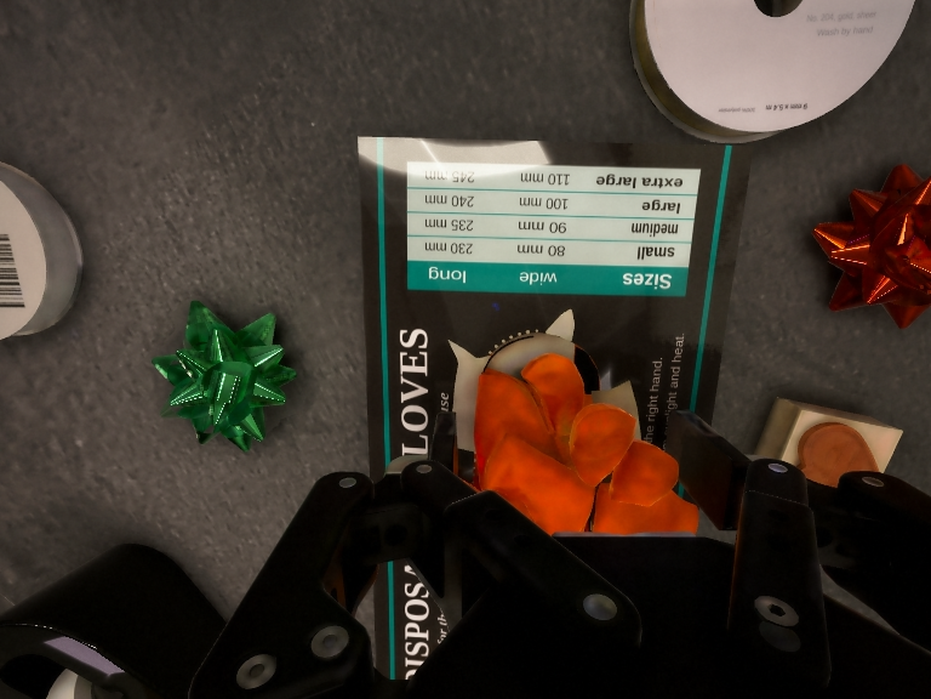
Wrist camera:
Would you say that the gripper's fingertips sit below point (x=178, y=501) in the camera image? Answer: no
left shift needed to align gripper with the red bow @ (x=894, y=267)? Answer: no
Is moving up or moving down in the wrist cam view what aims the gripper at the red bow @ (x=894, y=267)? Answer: up
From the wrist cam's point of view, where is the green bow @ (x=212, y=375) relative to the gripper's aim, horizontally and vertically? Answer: left: 5.8 in / up: 0.3 in
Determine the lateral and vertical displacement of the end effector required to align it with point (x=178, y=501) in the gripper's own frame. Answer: left: 7.5 in / down: 2.8 in
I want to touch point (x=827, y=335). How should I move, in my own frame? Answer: right: 5.6 in / up: 0.8 in / forward: 2.4 in
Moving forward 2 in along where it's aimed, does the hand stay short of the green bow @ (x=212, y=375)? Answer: no
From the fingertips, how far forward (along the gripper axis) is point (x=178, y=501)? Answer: 2.1 in
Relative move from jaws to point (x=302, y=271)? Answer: left: 4.5 in / up: 2.1 in / forward: 2.3 in
